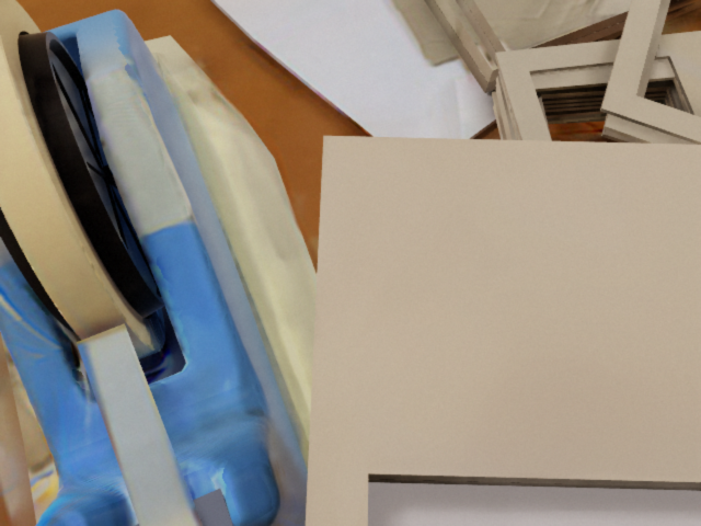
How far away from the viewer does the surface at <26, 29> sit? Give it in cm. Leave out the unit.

18.5

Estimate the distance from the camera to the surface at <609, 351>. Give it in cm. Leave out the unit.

10.8

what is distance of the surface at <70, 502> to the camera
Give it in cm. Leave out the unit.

15.2

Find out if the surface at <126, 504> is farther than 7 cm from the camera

yes

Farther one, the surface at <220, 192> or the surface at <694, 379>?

surface at <220, 192>

